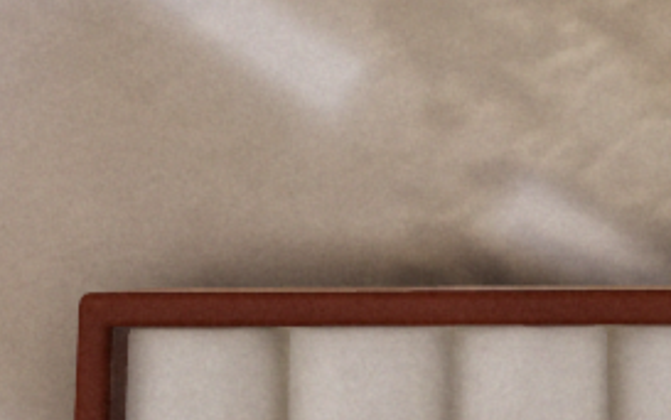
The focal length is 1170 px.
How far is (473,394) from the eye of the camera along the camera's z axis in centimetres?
10.7

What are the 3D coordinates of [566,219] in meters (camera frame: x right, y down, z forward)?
(0.026, 0.001, 0.128)

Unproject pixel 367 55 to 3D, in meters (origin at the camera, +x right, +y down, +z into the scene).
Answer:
(0.004, -0.018, 0.131)

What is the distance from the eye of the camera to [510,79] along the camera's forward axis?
13.0 cm

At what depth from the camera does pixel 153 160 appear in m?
0.133

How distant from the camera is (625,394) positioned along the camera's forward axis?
10.6 cm

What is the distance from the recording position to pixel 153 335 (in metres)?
0.109

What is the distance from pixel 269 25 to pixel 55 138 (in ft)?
0.089

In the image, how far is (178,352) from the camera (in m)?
0.108

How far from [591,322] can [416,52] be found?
42 mm

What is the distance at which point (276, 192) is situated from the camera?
0.132 meters

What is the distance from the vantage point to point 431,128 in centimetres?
13.0

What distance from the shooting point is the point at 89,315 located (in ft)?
0.351

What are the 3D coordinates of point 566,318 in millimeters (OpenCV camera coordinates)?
(21, 10, 103)
